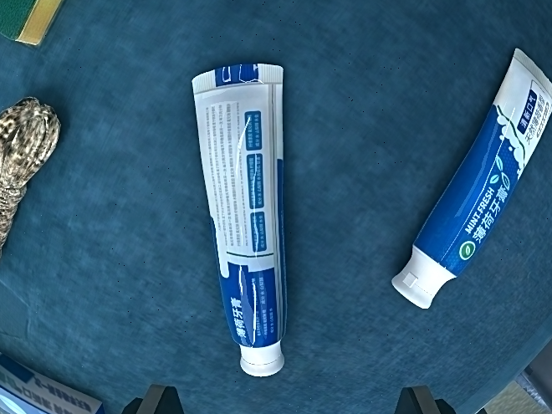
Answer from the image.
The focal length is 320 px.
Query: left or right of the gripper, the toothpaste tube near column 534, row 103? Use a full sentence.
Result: The toothpaste tube near column 534, row 103 lies to the gripper's right.
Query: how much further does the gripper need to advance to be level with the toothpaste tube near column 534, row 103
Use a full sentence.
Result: Along the tool axis, the toothpaste tube near column 534, row 103 sits beyond the tool tip by 10.9cm.
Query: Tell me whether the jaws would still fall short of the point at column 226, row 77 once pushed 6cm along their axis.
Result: yes
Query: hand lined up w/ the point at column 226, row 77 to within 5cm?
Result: no
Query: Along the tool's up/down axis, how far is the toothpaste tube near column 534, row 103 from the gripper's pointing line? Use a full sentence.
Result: The up/down move of the end effector in its own frame that lines it up with the toothpaste tube near column 534, row 103 is 11.0cm up.
